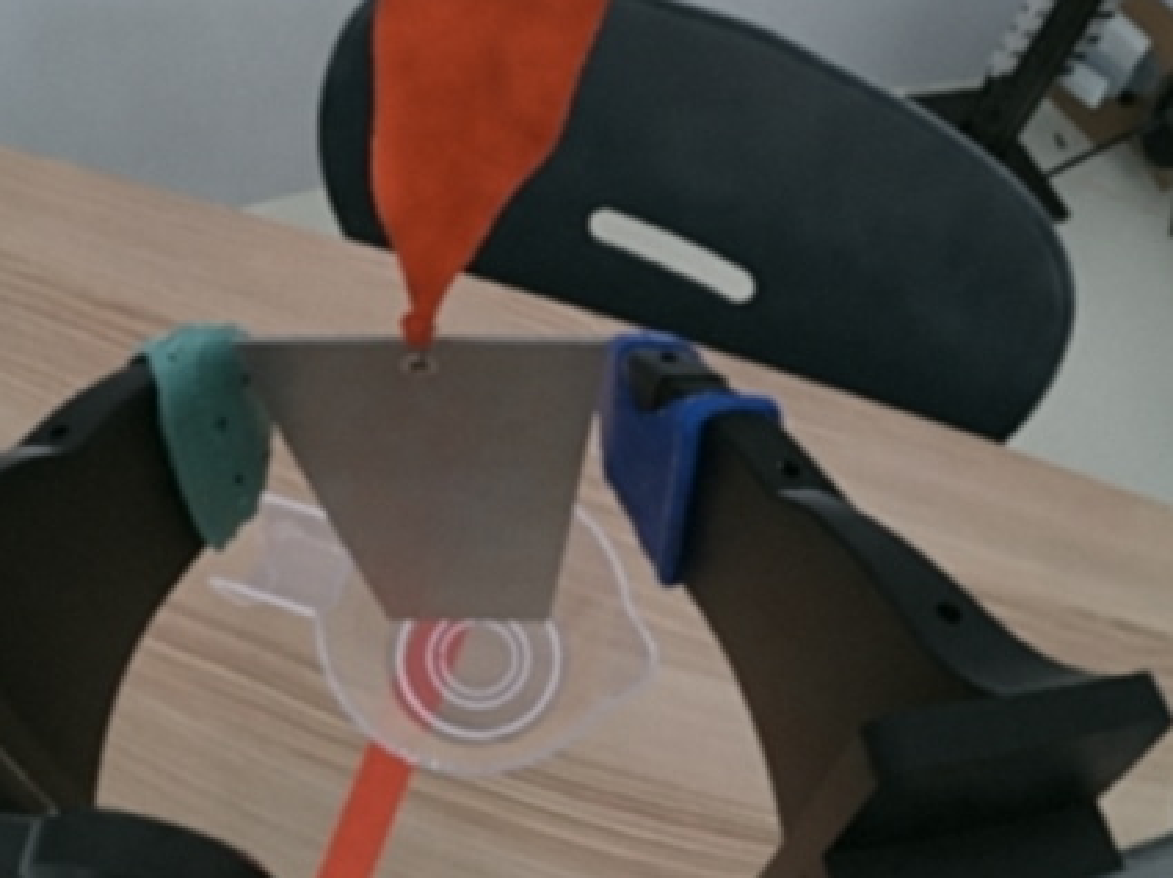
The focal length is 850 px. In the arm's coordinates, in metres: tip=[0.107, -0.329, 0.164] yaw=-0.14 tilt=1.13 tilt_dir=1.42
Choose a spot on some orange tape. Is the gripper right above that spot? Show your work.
Orange tape: pixel (365, 826)
Where the gripper would land: (474, 639)
Offset right in the image ≈ -0.041 m
Offset up in the image ≈ -0.074 m
Image right, in the arm's axes = (cos(yaw), sin(yaw)) = (cos(-0.14), sin(-0.14)) = (0.990, -0.140)
Image up, in the arm's axes = (-sin(yaw), cos(yaw)) = (0.140, 0.990)
Move = offset right * image right + offset up * image up = -0.041 * (0.990, -0.140) + (-0.074) * (0.140, 0.990) = (-0.051, -0.068) m
Goal = tip + move = (0.107, -0.329) + (-0.051, -0.068) = (0.056, -0.397) m
Distance to move = sqrt((-0.051)^2 + (-0.068)^2) = 0.085 m
Lined up (within 0.02 m)? 0.085 >= 0.02, so no
